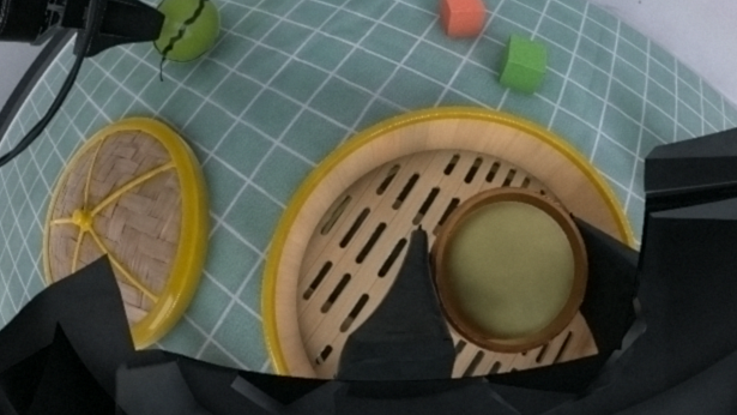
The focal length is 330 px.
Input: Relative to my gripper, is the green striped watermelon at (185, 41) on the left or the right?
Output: left
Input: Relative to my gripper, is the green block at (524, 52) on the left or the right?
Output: right
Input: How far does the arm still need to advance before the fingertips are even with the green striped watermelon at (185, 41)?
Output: roughly 17.4 cm
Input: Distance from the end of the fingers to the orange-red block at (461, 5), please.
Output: roughly 23.0 cm
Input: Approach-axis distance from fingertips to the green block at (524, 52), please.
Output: roughly 16.1 cm
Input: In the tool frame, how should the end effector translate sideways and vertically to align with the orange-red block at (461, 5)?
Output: right 2.5 cm, up 10.7 cm
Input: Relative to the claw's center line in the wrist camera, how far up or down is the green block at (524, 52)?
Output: up 7.0 cm
